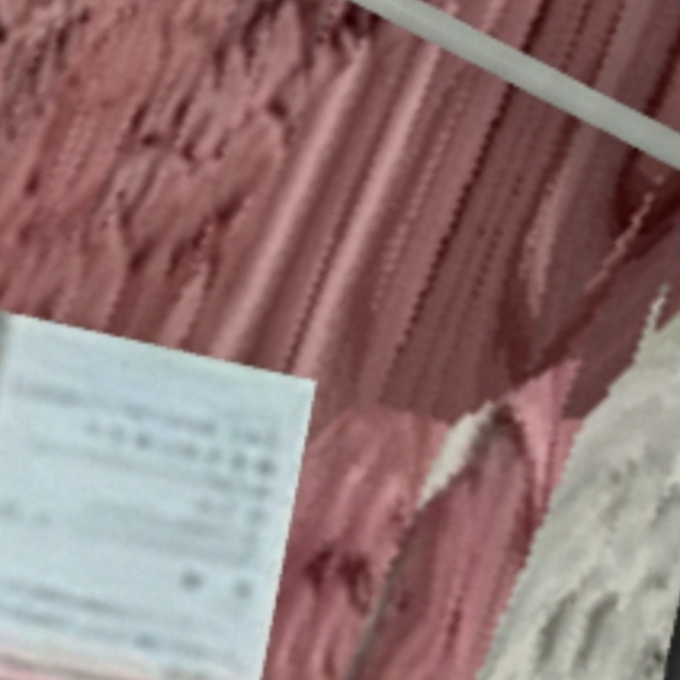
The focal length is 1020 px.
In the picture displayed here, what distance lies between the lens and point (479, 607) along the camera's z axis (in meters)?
0.137

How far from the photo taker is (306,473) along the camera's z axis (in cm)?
13.5

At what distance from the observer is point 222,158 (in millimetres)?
137

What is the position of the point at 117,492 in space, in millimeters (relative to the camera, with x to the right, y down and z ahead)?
(-25, 17, 110)

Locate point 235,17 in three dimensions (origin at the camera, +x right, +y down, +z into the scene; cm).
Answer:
(-1.5, -4.3, 14.0)

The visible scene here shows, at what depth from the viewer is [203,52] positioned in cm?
13.9

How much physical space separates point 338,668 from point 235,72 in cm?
8.0

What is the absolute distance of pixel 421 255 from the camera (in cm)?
14.2

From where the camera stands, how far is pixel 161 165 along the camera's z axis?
13.6 centimetres

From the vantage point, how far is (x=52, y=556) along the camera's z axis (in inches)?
4.24

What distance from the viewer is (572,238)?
5.75 inches

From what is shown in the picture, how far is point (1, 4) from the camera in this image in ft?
0.438

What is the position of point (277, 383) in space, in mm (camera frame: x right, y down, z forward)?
(-7, 5, 115)
